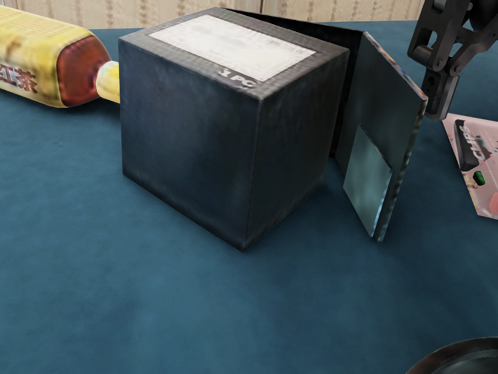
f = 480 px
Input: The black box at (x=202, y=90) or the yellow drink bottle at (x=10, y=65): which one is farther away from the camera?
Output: the yellow drink bottle
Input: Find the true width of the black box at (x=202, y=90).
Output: 165 millimeters
